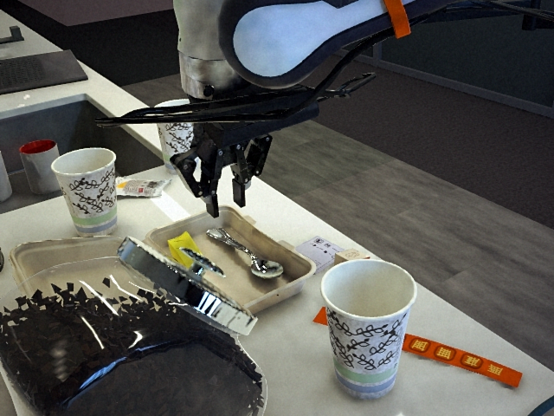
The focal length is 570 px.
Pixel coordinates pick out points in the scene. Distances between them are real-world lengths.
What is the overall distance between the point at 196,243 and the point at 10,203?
711 mm

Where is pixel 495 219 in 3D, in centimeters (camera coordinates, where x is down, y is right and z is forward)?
(5.1, 94.4, 246.0)

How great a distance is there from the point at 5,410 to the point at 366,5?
1.688 feet

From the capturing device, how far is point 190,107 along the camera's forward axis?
2.029ft

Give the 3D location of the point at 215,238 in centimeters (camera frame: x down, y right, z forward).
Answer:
(4.4, -8.6, 80.6)

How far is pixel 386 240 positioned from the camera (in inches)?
93.11

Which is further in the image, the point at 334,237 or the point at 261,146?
the point at 334,237

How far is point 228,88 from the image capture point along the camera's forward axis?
634 millimetres

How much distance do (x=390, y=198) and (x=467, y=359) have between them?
83.68 inches

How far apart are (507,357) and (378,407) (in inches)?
6.07

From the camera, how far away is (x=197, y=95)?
0.641 metres

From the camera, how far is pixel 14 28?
202.6 cm

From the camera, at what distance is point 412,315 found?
0.656 m

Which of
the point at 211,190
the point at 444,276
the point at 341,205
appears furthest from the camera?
the point at 341,205

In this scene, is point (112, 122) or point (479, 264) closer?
point (112, 122)

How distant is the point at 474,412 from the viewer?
53.4 cm

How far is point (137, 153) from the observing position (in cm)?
125.8
